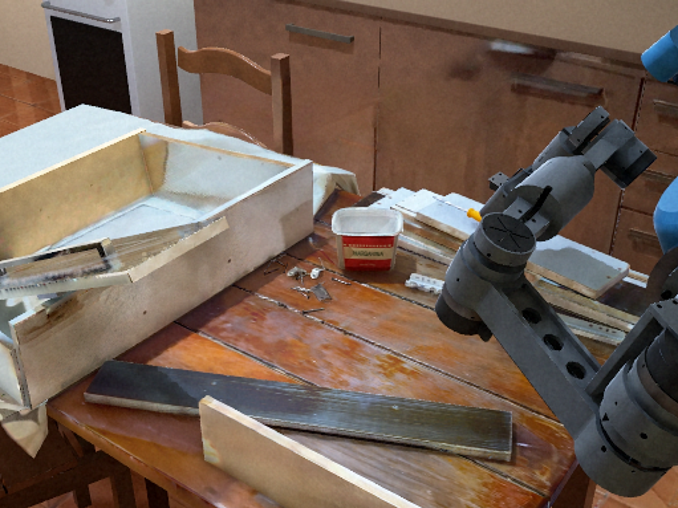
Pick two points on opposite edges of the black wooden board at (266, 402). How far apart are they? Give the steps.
Physical span ≈ 59.0 cm
Edge pixels: (92, 378), (511, 436)
Span in the image = √((511 − 92)² + (436 − 378)²) = 423 px
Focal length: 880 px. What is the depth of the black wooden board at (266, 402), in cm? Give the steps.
Distance from the camera = focal length × physical span / span in the image = 880 × 59.0 / 423 = 122.7 cm
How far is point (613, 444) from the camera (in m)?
0.840
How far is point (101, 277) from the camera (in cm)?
108.8
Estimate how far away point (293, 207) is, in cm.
158.3
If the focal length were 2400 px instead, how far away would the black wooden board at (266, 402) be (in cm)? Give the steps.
Distance from the camera = focal length × physical span / span in the image = 2400 × 59.0 / 423 = 334.8 cm
